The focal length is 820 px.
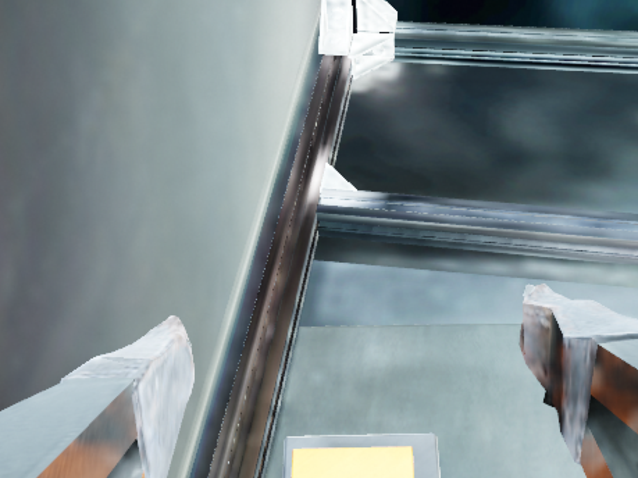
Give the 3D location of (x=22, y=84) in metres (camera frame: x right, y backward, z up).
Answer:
(-0.067, -0.186, 0.035)

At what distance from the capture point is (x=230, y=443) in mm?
357

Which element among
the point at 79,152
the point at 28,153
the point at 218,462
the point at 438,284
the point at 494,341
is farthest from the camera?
the point at 438,284

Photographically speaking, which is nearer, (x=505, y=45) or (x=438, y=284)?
(x=438, y=284)

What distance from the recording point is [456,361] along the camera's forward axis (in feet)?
1.303

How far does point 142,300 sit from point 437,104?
1.016ft

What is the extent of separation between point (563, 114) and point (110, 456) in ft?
1.487

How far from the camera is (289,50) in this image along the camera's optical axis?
17.90 inches

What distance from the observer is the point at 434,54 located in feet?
1.800

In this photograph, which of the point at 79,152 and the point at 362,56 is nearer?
the point at 79,152

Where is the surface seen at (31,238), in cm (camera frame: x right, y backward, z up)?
(-6.8, -19.5, 0.0)

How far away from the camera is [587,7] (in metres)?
0.570

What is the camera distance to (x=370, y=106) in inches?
20.85

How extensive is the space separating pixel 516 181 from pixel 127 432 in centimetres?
39.1

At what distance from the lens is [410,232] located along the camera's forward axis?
44.8 cm

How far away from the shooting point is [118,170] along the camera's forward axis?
241mm

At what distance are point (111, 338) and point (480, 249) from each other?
247 millimetres

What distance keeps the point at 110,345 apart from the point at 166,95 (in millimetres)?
85

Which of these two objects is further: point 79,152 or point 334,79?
point 334,79

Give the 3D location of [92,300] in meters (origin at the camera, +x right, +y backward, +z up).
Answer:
(-0.064, -0.231, -0.017)

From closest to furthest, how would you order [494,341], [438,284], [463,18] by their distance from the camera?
1. [494,341]
2. [438,284]
3. [463,18]

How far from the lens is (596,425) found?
4.86 inches

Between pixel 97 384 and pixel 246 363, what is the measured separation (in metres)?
0.267
